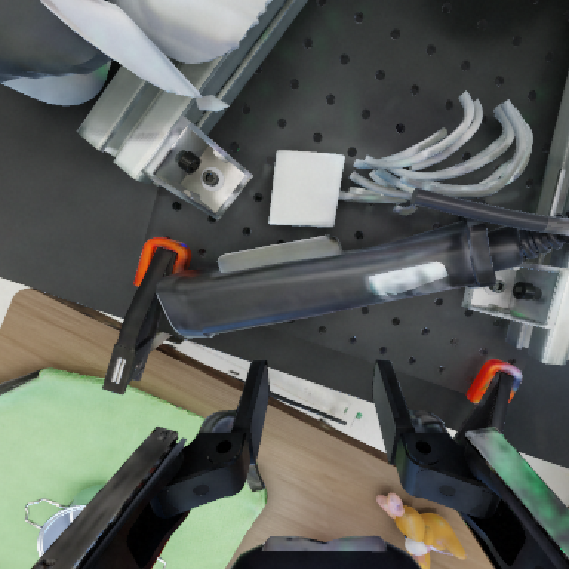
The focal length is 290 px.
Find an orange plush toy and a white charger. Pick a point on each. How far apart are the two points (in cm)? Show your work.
Orange plush toy: pixel (427, 531), depth ≈ 28.7 cm
White charger: pixel (303, 172), depth ≈ 18.2 cm
Offset across the image ≈ 33.2 cm
Depth offset = 28.7 − 18.2 = 10.5 cm
Total distance = √(offset across the image² + depth offset²) = √(33.2² + 10.5²) = 34.8 cm
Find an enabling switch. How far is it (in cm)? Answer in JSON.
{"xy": [356, 280], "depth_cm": 16.6}
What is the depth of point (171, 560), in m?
0.314
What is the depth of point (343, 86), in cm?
19.4
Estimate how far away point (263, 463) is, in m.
0.298
